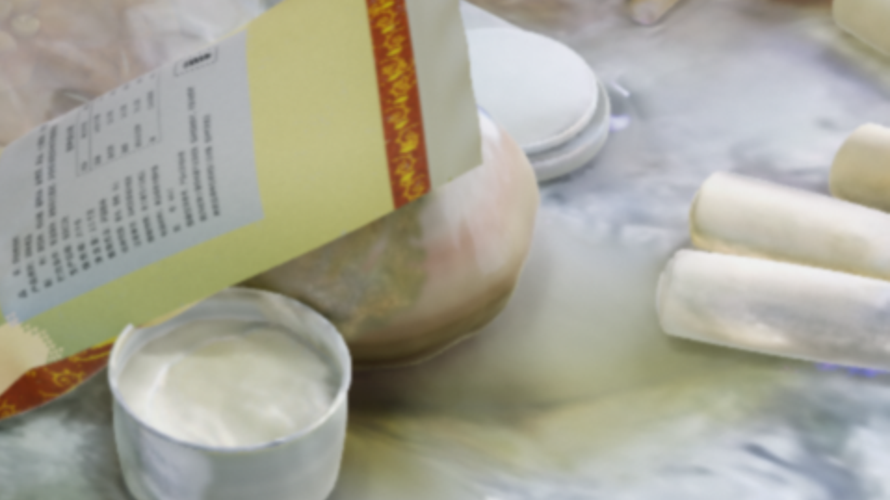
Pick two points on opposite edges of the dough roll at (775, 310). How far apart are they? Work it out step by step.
True span ≈ 6.2 cm
Endpoints: (769, 353), (783, 262)
Apparent span = √((783 − 769)² + (353 − 262)²) = 92 px
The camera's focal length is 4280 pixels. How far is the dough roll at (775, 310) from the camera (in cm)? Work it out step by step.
Distance from the camera = focal length × true span / apparent span = 4280 × 6.2 / 92 = 288.4 cm
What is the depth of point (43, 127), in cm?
296.2
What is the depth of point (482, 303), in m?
2.864
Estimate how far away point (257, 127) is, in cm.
283.3
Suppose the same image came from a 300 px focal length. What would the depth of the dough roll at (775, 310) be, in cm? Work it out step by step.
Distance from the camera = focal length × true span / apparent span = 300 × 6.2 / 92 = 20.2 cm
